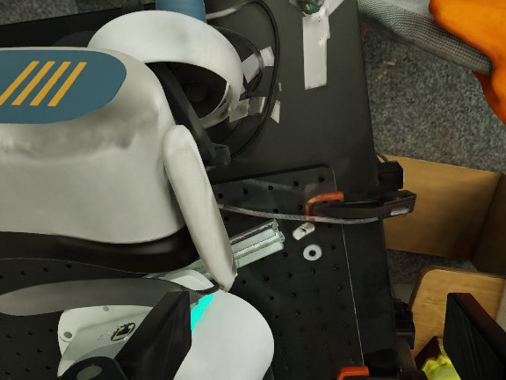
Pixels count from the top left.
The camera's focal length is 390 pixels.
Prompt: Along the tool's pointing axis, how far past the tip is the headset at (41,145) in centimeters?
Response: 1.8 cm.

Prompt: Say how far the tool tip is from the silver aluminium profile at (272,239).
[1] 4.4 cm
[2] 13.8 cm
[3] 24.6 cm
[4] 7.8 cm
Response: [3] 24.6 cm

Prompt: how much sideways and how much vertical for the gripper to target the headset at (41,145)
[1] right: 10.5 cm, down: 5.4 cm
[2] left: 10.5 cm, down: 5.4 cm
[3] right: 10.5 cm, up: 5.4 cm
[4] left: 10.5 cm, up: 5.4 cm
Response: [4] left: 10.5 cm, up: 5.4 cm

Prompt: How far left or right should I steer the arm to line up with the clamp at (385,206)?
[1] right: 6.7 cm
[2] left: 6.7 cm
Response: [1] right: 6.7 cm

